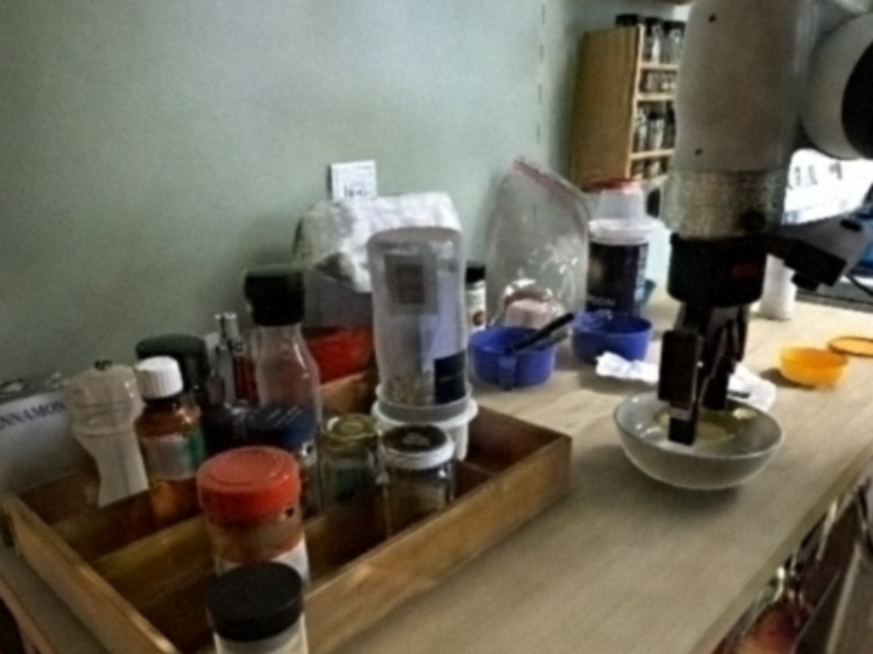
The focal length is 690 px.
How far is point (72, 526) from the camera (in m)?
0.475
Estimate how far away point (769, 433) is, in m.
0.609
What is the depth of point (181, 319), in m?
0.686
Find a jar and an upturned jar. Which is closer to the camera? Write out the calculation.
Jar: at (259, 616), depth ≈ 30.1 cm
Upturned jar: at (430, 352), depth ≈ 56.1 cm
Comparison: 30.1 < 56.1
Answer: jar
